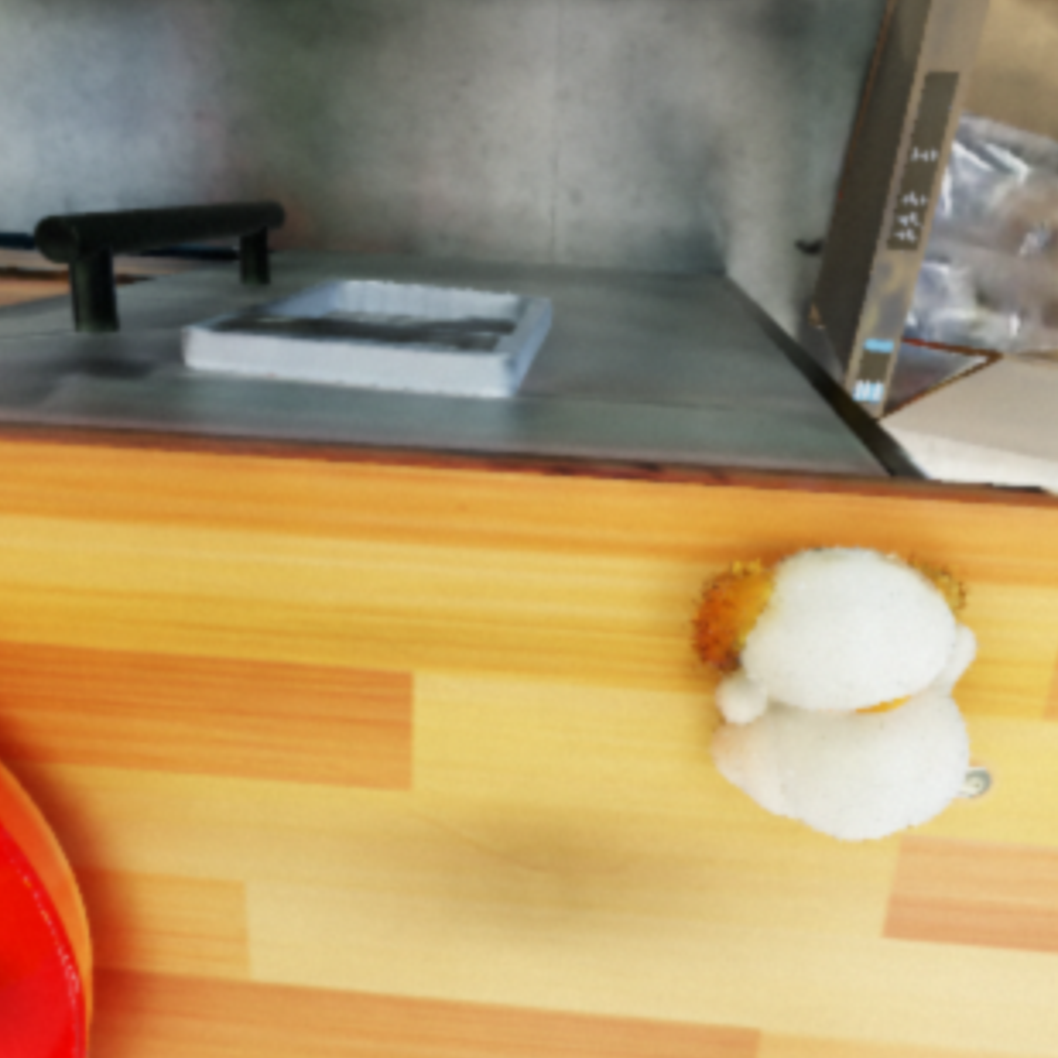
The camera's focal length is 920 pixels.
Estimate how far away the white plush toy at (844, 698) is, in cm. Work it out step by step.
Real size ≈ 5.3 cm
Edge pixels: (817, 548), (871, 838)
Apparent size = √((871 - 817)² + (838 - 548)²) = 295 px
Depth = focal length × real size / apparent size = 920 × 5.3 / 295 = 16.5 cm
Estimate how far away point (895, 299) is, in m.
0.360
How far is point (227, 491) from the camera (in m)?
0.188
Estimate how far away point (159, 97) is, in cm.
69.8
